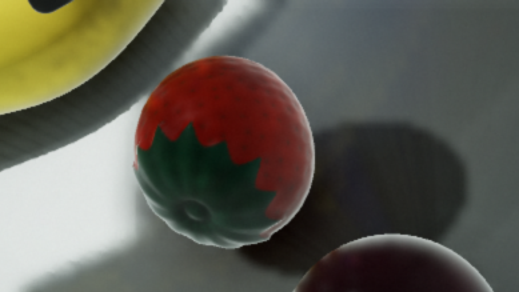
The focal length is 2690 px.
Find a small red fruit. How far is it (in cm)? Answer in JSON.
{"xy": [238, 119], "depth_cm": 64.0}
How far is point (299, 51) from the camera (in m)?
0.706
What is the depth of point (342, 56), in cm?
69.8
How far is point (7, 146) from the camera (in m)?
0.727
